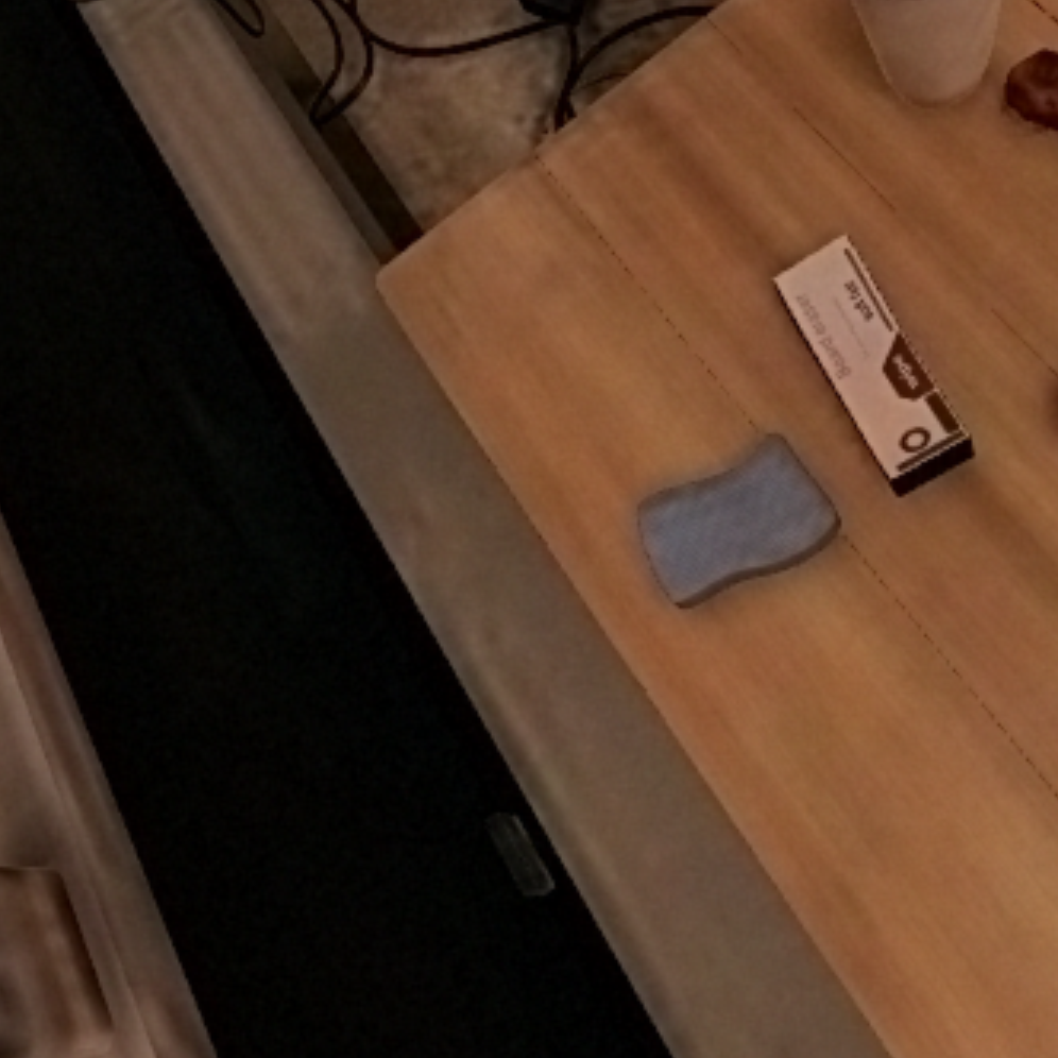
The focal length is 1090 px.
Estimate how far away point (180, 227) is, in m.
0.97
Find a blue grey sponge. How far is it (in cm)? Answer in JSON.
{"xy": [718, 536], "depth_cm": 64.1}
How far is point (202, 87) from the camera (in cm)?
100.1
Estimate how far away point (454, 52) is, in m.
1.45
